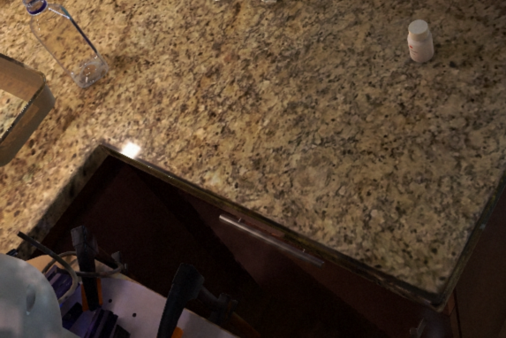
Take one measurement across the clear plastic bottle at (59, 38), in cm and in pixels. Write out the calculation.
True size ≈ 6.1 cm
Edge pixels: (46, 49), (77, 24)
Size in pixels = √((77 − 46)² + (49 − 24)²) = 40 px
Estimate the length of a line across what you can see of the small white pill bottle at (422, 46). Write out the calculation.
True size ≈ 3.2 cm
Edge pixels: (409, 49), (432, 45)
Size in pixels = √((432 − 409)² + (49 − 45)²) = 23 px
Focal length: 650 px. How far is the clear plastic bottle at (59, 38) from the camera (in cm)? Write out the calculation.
Depth = focal length × true size / size in pixels = 650 × 6.1 / 40 = 99.1 cm
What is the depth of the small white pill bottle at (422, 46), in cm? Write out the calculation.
Depth = focal length × true size / size in pixels = 650 × 3.2 / 23 = 90.4 cm
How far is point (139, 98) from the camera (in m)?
1.031
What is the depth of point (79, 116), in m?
1.047
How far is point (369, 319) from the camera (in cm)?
122.7
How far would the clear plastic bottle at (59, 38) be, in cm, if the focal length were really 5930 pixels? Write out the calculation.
Depth = focal length × true size / size in pixels = 5930 × 6.1 / 40 = 904.3 cm
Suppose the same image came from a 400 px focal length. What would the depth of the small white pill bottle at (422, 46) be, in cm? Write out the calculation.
Depth = focal length × true size / size in pixels = 400 × 3.2 / 23 = 55.7 cm
